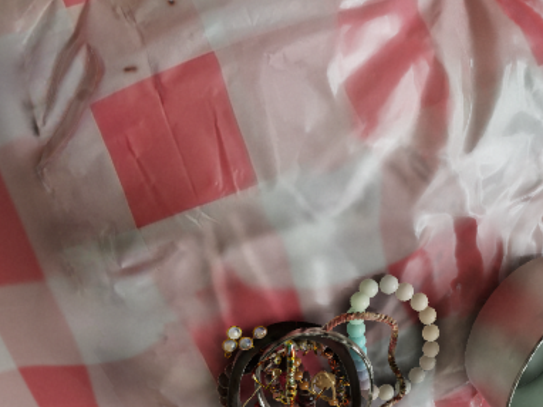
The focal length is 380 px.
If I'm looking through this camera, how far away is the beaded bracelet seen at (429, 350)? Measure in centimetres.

17.9 centimetres

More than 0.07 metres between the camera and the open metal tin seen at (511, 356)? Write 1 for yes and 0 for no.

1

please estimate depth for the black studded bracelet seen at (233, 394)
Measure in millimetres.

173 millimetres

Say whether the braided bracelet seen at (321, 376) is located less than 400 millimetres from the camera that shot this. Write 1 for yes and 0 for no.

1

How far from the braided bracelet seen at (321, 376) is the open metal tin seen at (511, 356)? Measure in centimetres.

9.5 centimetres

